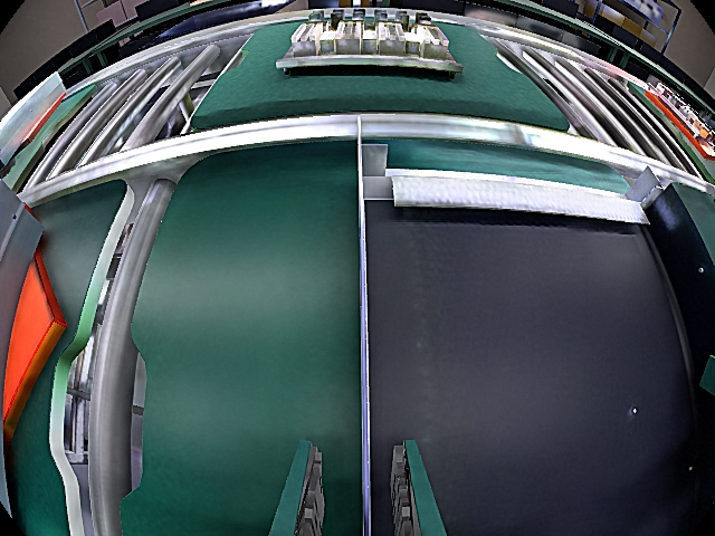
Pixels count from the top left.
which nearer the surface at [526, 422] or the steel roller at [585, 111] - The surface at [526, 422]
the surface at [526, 422] ↔ the steel roller at [585, 111] distance - 588 mm
shallower of the surface at [542, 152] and the surface at [44, 325] - The surface at [44, 325]
the surface at [442, 405] camera depth - 125 mm
closer one (the surface at [609, 109], the surface at [666, 247]) - The surface at [666, 247]
distance between the surface at [442, 405] and the surface at [666, 247] - 243 mm
